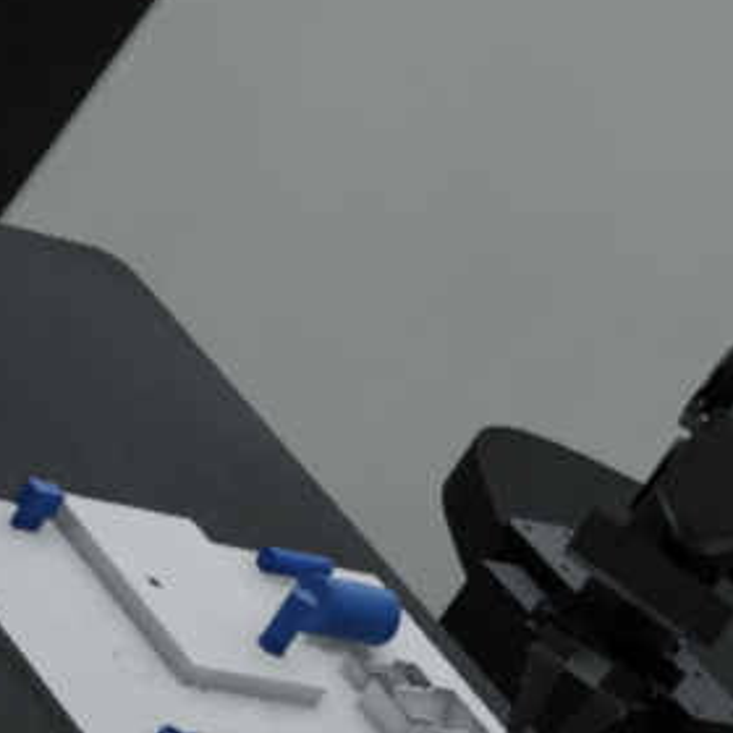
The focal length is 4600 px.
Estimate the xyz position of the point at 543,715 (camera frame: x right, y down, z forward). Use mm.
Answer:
(108, 213, 2803)

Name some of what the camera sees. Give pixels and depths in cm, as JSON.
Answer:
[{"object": "large blue cylinder", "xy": [378, 613], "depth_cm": 257.7}]

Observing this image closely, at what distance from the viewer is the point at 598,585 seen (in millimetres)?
2409

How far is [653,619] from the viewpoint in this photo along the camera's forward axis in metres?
2.40

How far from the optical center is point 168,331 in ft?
9.43

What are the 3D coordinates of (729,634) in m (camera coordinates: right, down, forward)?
(0.304, 0.225, 3.849)

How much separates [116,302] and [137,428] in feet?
0.59

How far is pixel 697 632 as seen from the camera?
232.6cm

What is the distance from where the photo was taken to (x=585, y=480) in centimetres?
397.6

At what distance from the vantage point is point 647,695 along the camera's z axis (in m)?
2.45

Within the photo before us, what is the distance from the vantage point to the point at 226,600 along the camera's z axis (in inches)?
98.55

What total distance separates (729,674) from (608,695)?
140.8cm

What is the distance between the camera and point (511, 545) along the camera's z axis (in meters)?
2.89
